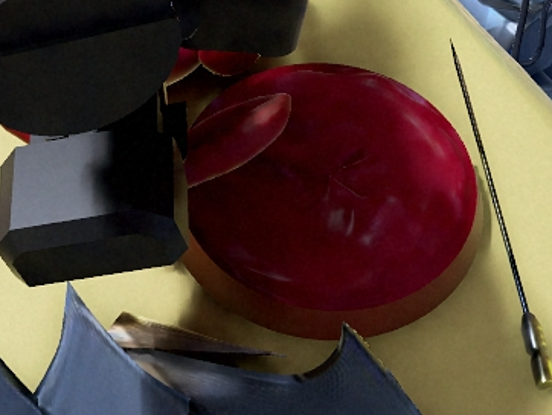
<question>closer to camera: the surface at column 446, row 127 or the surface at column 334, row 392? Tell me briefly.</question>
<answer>The surface at column 334, row 392, it seems.</answer>
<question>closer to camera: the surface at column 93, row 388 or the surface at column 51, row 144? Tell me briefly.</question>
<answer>The surface at column 51, row 144, it seems.</answer>
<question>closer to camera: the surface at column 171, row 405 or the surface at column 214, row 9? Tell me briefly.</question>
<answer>The surface at column 214, row 9, it seems.</answer>
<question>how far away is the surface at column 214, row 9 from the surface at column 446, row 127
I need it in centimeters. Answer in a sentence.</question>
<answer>The distance is about 20.2 cm.</answer>
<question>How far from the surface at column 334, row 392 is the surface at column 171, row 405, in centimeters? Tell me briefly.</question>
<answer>6.4 cm</answer>
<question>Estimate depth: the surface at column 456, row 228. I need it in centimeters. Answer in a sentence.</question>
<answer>The depth is 58.0 cm.</answer>
